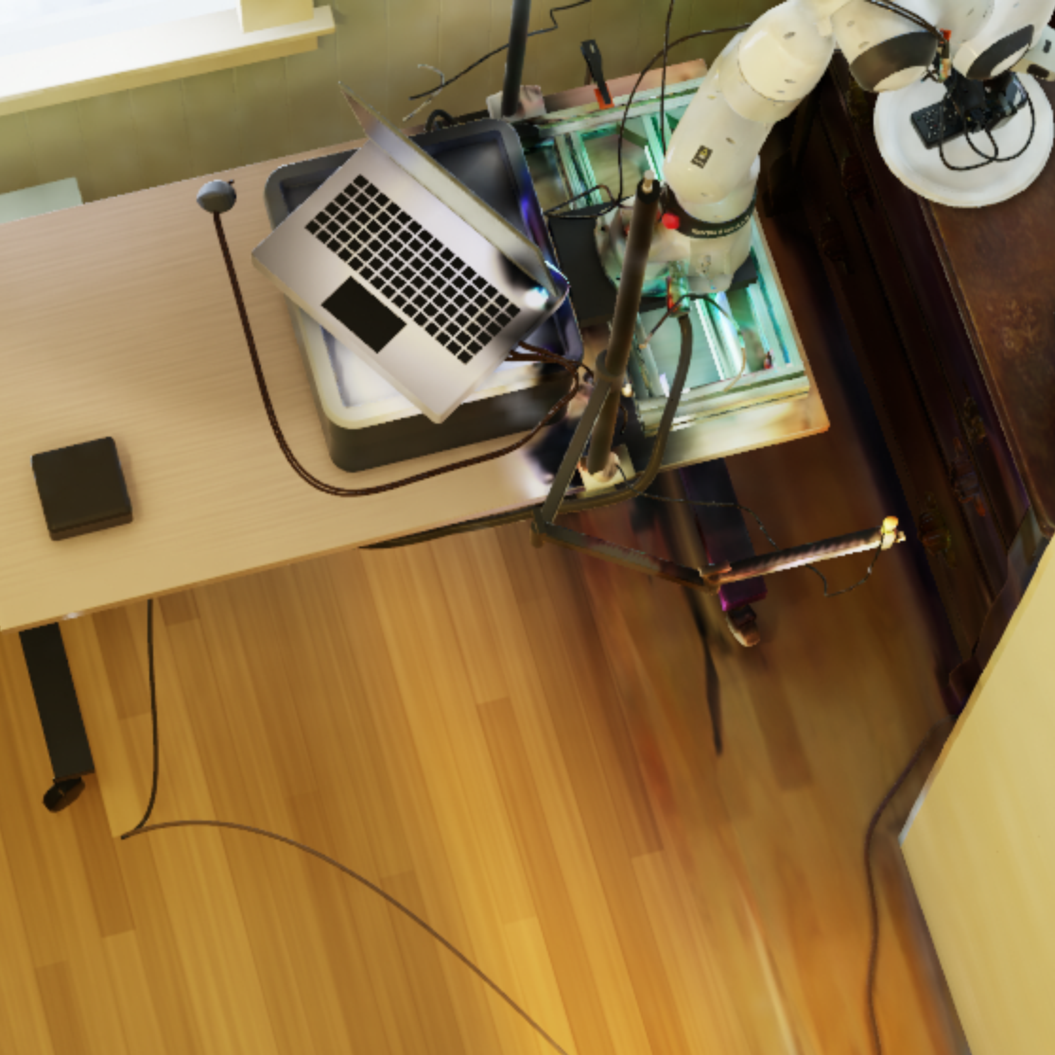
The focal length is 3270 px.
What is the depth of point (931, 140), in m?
4.636
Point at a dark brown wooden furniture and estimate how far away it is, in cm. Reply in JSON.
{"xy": [836, 235], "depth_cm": 531.5}
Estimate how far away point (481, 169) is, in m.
4.531
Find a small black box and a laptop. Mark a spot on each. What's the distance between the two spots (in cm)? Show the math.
Small black box: pixel (101, 496), depth ≈ 450.6 cm
Laptop: pixel (380, 241), depth ≈ 443.5 cm
Difference in the image plane ≈ 51.4 cm
Depth difference = 450.6 − 443.5 = 7.1 cm
Straight-line distance = √(difference in the image plane² + depth difference²) = √(51.4² + 7.1²) = 51.9 cm
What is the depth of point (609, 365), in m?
4.219
